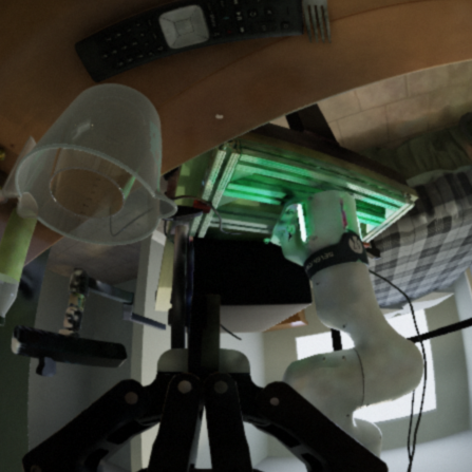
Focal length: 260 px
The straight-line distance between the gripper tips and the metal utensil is 9.9 inches.
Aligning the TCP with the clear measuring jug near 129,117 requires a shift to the left.
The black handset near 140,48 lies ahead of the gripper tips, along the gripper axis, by 6.1 inches.
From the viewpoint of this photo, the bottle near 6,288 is 12.3 inches away.
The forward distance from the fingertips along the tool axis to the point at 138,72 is 7.6 inches.
